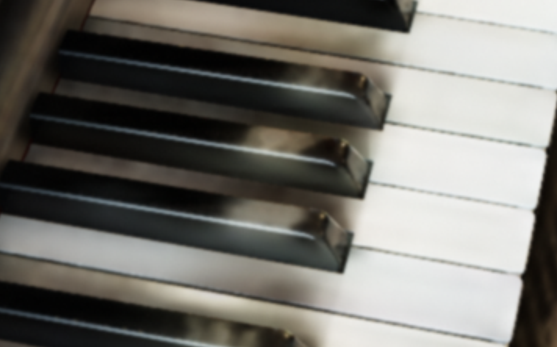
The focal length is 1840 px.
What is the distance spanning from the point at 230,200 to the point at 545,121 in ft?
0.324

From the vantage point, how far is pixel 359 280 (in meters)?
0.499

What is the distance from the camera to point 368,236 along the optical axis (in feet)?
1.670

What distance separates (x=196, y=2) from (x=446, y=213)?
0.113 m

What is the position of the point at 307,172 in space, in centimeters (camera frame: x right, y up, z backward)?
(0.8, 0.0, -51.7)

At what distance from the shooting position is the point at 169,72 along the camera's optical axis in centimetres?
54.1

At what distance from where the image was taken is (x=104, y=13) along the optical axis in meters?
0.570

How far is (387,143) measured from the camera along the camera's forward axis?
53.2 centimetres

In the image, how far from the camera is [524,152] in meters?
0.528

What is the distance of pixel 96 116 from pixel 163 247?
46 millimetres

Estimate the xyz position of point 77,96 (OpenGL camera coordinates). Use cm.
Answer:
(-6.0, 2.3, -54.7)

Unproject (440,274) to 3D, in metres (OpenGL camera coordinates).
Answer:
(0.044, -0.027, -0.500)

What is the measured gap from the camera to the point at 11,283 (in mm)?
488

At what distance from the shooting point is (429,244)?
19.95 inches

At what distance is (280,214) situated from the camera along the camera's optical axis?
50.0 cm

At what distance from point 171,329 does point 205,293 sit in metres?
0.025

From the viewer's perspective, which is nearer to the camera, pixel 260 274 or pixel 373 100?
pixel 260 274

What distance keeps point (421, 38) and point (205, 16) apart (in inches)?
2.63

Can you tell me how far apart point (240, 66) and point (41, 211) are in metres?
0.073
